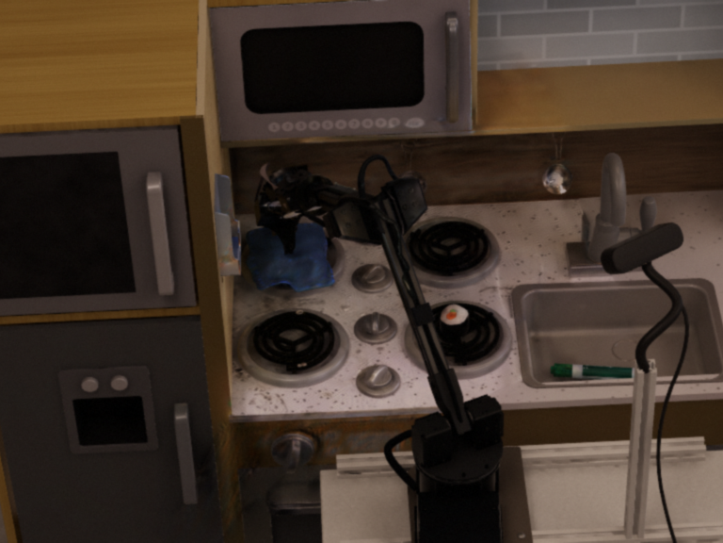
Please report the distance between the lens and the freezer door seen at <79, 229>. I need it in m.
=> 2.49 m.
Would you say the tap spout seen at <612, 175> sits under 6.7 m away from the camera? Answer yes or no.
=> Yes.
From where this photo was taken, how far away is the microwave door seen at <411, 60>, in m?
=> 2.64 m.
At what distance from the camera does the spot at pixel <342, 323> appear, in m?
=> 2.81 m.
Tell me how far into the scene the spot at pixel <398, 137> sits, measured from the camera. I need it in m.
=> 2.71 m.
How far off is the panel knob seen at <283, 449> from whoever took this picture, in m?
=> 2.72 m.
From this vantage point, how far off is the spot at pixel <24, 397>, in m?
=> 2.66 m.
